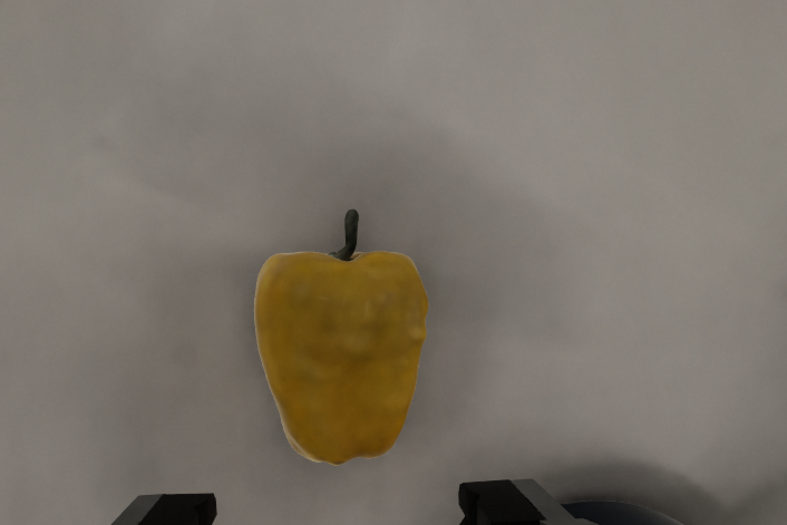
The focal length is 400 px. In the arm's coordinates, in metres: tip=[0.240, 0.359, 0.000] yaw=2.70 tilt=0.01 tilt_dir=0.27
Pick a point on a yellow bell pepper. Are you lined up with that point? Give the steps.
Yellow bell pepper: at (358, 357)
Where the gripper would land: (336, 412)
Error right in the image ≈ 0.008 m
Error up in the image ≈ 0.023 m
Image right, in the arm's axes = (cos(yaw), sin(yaw)) = (cos(2.70), sin(2.70)) = (-0.904, 0.427)
Image up, in the arm's axes = (-sin(yaw), cos(yaw)) = (-0.427, -0.904)
Move = error right × image right + error up × image up = 0.008 × (-0.904, 0.427) + 0.023 × (-0.427, -0.904) = (-0.017, -0.017) m
Goal = tip + move = (0.240, 0.359) + (-0.017, -0.017) = (0.223, 0.342) m
Distance to move = √((-0.017)² + (-0.017)²) = 0.024 m
Lined up (within 0.02 m)? 0.024 ≥ 0.02, so no
